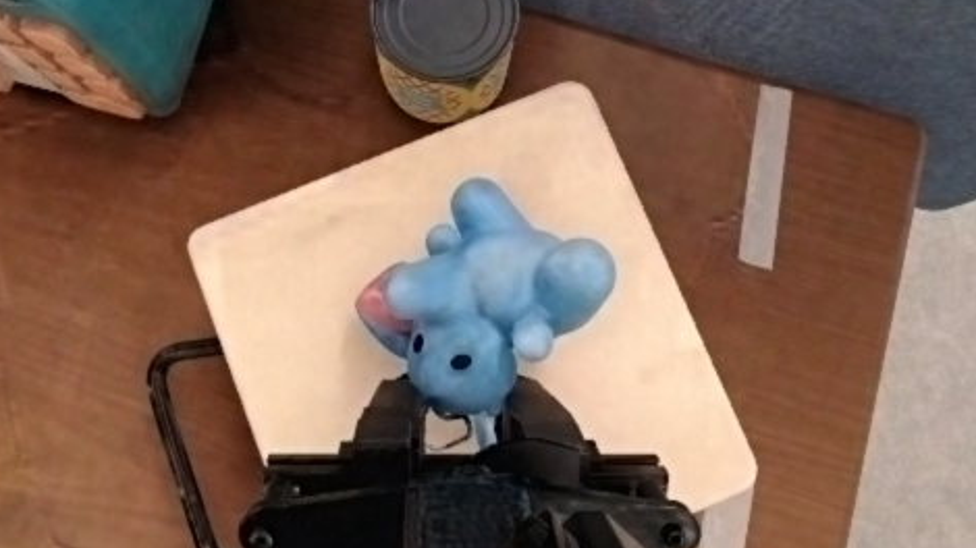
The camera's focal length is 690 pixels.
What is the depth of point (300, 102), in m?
0.344
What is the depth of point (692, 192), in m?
0.340
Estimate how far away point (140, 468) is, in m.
0.319
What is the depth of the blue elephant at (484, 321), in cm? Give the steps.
Real size ≈ 4.1 cm
Endpoints: (410, 263), (535, 362)
Size in pixels = √((535 - 410)² + (362 - 263)²) = 159 px
Distance = focal length × real size / size in pixels = 690 × 4.1 / 159 = 17.8 cm
